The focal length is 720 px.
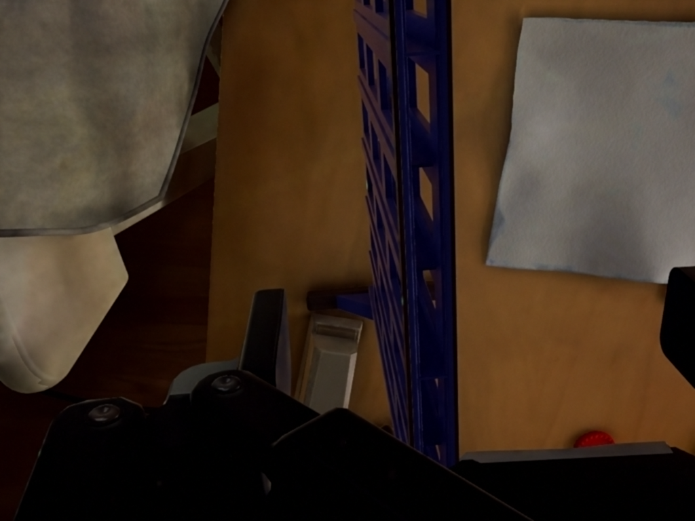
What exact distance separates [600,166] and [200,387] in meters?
0.40

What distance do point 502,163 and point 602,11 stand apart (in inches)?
4.21

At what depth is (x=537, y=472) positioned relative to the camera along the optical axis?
9.7 centimetres

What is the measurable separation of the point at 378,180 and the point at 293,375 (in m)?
0.24

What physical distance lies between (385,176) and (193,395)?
17.7 centimetres

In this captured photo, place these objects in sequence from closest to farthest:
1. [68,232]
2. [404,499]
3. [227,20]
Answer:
[404,499] → [68,232] → [227,20]

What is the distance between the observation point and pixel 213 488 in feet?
0.37

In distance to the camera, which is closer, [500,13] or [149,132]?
[149,132]

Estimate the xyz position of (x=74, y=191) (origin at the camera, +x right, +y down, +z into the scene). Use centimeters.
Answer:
(-11.7, -2.9, 30.6)

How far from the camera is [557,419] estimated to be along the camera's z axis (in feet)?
1.78

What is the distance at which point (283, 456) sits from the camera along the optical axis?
95mm

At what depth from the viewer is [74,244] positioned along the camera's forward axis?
13.95 inches

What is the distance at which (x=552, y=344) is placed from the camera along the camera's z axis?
51.7cm

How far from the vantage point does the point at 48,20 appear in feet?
0.95

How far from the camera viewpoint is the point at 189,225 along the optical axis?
124.6cm

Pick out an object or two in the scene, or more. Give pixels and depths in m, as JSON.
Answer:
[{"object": "blue grid rack", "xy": [398, 311], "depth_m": 0.266}]

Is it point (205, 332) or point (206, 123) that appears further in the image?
point (205, 332)

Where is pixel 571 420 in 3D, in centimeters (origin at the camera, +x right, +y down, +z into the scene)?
(17.0, 12.1, 54.2)
